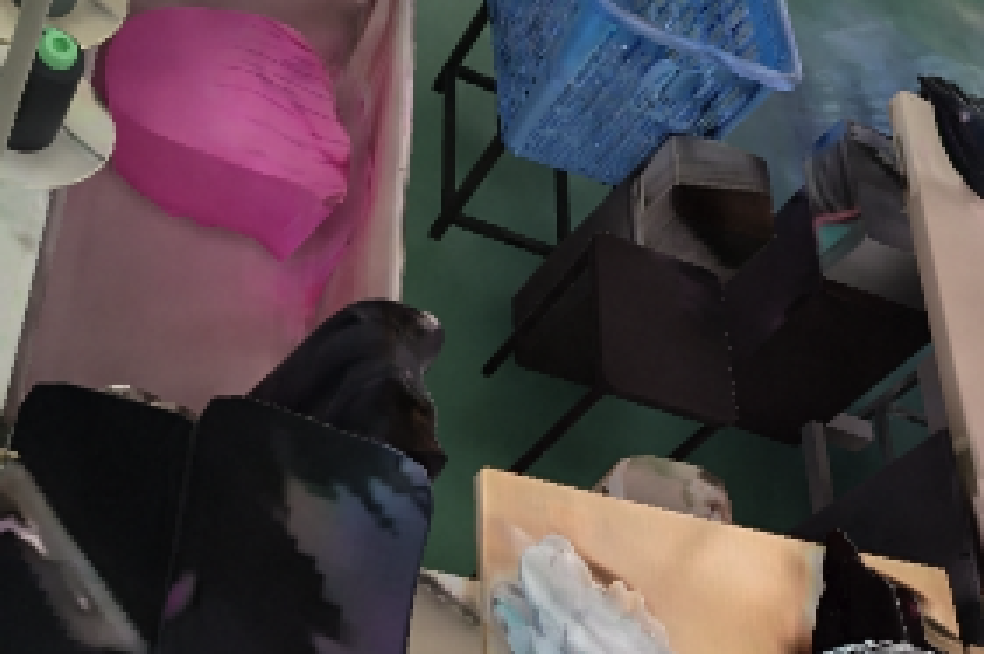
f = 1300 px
Prompt: With the gripper opened to 0.5 ft, will the pink cloth at <229, 106> fit between the fingers?
Response: No

Prompt: Let me check the distance from the pink cloth at <229, 106> to the blue basket at <586, 36>. No need to be exact.
Response: 2 ft

Prompt: which is nearer, the blue basket at <586, 36> or the pink cloth at <229, 106>
Response: The pink cloth

